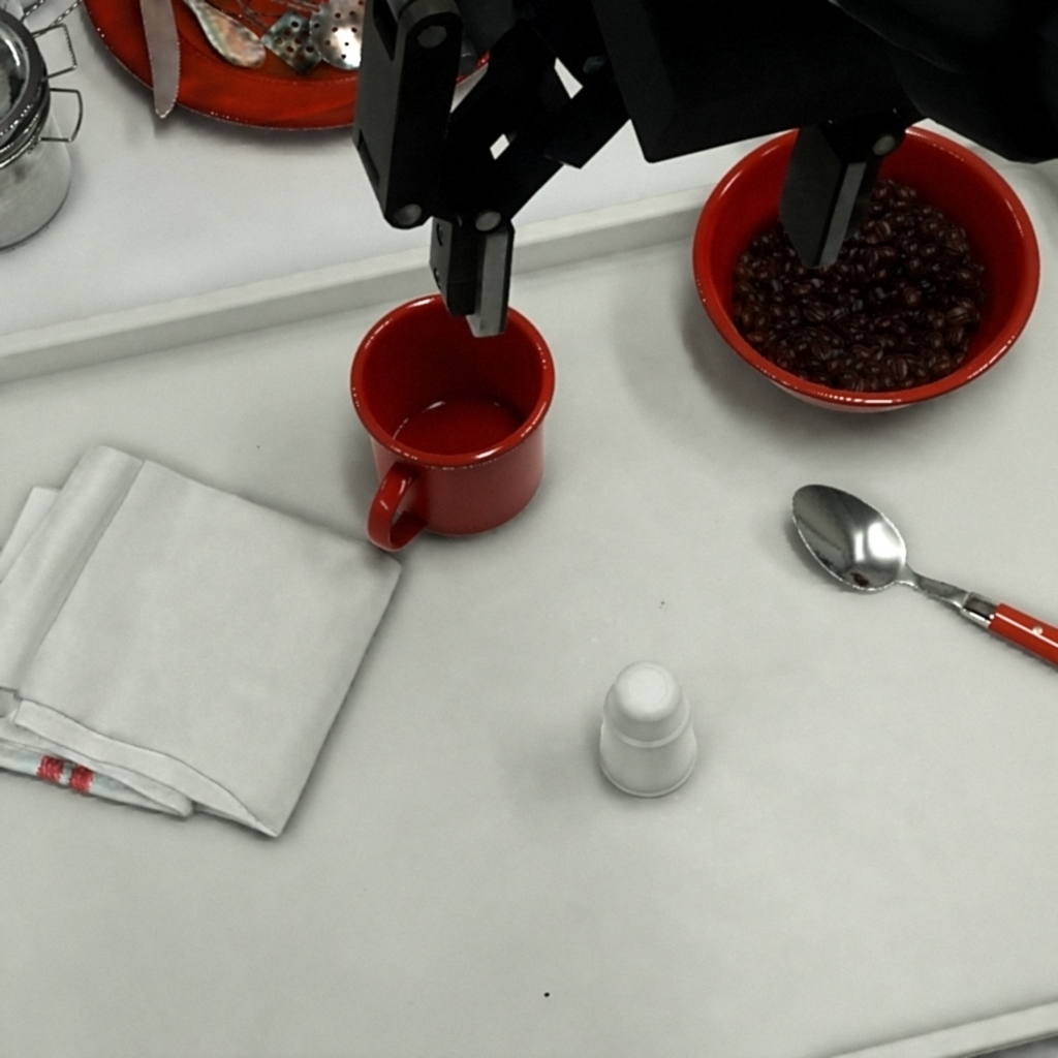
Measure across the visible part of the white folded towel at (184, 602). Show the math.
Real size ≈ 15.7 cm
Opposite edges: (111, 798), (226, 493)
Size in the image = √((226 − 111)² + (798 − 493)²) = 326 px
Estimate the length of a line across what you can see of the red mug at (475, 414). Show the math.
Real size ≈ 8.3 cm
Opposite edges: (364, 428), (549, 406)
Size in the image = √((549 − 364)² + (428 − 406)²) = 186 px
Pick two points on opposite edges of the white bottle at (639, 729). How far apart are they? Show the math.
Real size ≈ 3.9 cm
Opposite edges: (601, 729), (691, 729)
Size in the image = 691 − 601 = 90 px
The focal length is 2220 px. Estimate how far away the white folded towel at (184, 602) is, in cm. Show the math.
Distance from the camera = focal length × real size ÷ size in the image = 2220 × 15.7 ÷ 326 = 106.9 cm
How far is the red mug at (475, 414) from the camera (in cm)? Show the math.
Distance from the camera = focal length × real size ÷ size in the image = 2220 × 8.3 ÷ 186 = 99.1 cm
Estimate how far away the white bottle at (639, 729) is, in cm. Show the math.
Distance from the camera = focal length × real size ÷ size in the image = 2220 × 3.9 ÷ 90 = 96.2 cm
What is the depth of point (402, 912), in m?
0.966
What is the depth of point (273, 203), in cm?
115.2
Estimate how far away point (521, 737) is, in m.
1.002
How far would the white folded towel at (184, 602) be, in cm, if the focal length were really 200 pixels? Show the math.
Distance from the camera = focal length × real size ÷ size in the image = 200 × 15.7 ÷ 326 = 9.6 cm
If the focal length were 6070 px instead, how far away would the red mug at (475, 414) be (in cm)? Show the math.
Distance from the camera = focal length × real size ÷ size in the image = 6070 × 8.3 ÷ 186 = 270.9 cm
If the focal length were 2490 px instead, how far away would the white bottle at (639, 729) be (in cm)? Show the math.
Distance from the camera = focal length × real size ÷ size in the image = 2490 × 3.9 ÷ 90 = 107.9 cm
